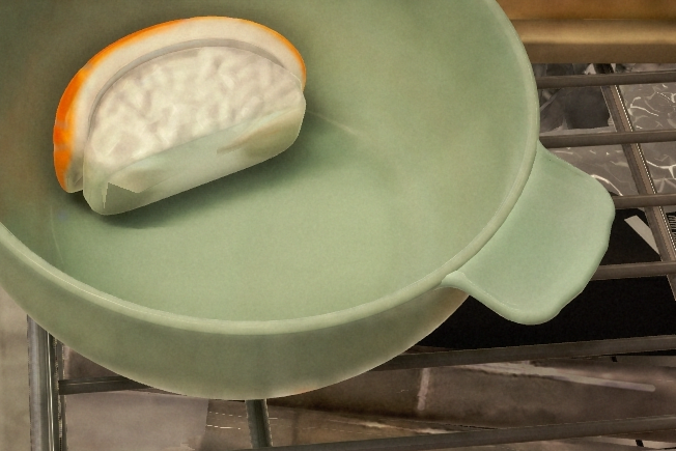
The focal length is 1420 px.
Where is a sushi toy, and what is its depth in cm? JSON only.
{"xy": [165, 84], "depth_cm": 30.8}
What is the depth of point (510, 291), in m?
0.257
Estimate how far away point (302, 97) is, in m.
0.314
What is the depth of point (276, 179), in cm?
32.8
